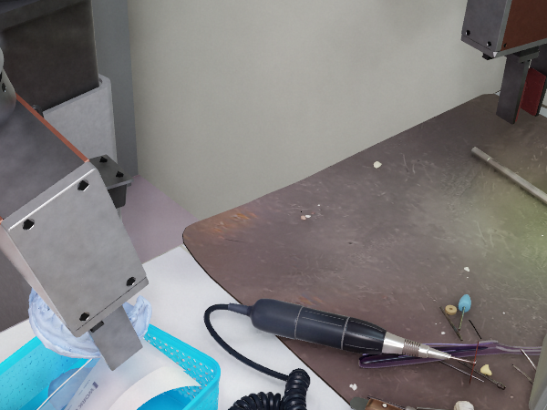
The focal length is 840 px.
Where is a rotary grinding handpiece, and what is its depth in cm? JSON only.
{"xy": [325, 333], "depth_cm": 66.6}
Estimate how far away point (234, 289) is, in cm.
74.2
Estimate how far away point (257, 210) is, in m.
0.84
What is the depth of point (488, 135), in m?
0.95
